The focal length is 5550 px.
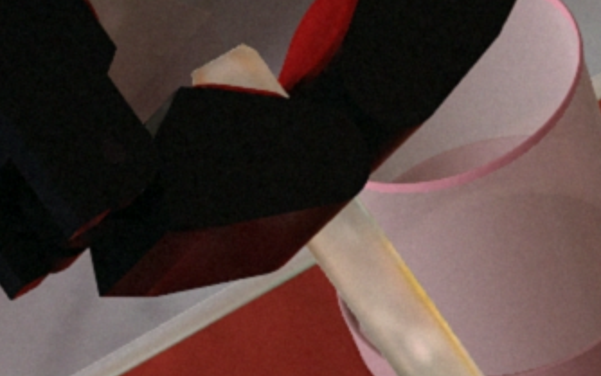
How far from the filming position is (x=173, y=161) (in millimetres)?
1215

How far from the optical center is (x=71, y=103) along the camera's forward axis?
1207mm

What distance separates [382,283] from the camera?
1.266m

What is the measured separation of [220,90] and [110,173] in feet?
0.128

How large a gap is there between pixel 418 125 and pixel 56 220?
0.312 ft

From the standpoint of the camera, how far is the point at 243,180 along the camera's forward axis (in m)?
1.221

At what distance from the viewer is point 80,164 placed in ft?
3.940

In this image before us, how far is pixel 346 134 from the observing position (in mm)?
1239

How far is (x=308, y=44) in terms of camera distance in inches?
50.09

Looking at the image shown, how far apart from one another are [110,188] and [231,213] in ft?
0.098

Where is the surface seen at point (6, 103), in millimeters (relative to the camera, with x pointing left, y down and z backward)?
(63, -18, -1200)

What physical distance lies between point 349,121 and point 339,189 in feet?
0.060

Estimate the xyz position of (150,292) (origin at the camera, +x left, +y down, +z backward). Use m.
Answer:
(0.033, 0.023, -1.239)

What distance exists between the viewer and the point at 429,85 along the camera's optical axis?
1.256 m

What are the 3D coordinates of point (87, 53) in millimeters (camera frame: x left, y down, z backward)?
(47, -30, -1215)

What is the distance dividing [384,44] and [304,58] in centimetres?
2.2

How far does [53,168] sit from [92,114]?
18mm

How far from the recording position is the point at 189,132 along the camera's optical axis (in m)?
1.220
